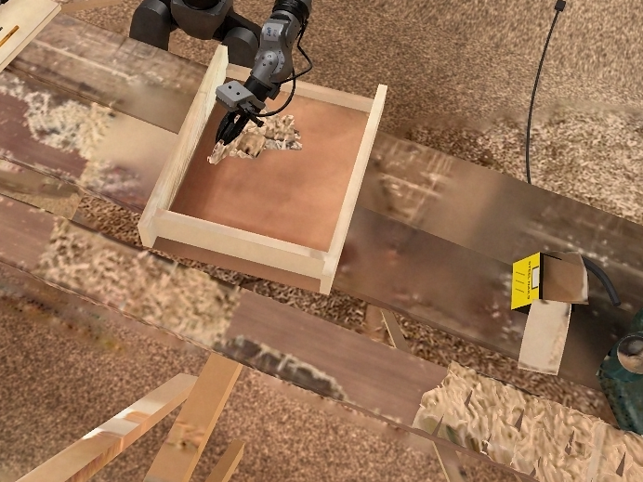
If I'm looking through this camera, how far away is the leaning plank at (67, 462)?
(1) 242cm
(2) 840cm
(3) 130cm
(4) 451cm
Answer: (3) 130cm
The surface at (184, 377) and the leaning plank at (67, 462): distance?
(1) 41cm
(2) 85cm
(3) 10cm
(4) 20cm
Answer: (2) 85cm
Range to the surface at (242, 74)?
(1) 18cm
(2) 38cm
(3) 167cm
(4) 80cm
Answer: (3) 167cm
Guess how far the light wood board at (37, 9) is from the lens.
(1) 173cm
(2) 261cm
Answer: (1) 173cm
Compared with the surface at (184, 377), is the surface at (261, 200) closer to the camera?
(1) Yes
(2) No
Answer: (1) Yes
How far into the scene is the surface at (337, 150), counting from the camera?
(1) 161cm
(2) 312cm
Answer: (1) 161cm
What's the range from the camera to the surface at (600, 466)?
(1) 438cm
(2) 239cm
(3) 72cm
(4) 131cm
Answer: (4) 131cm
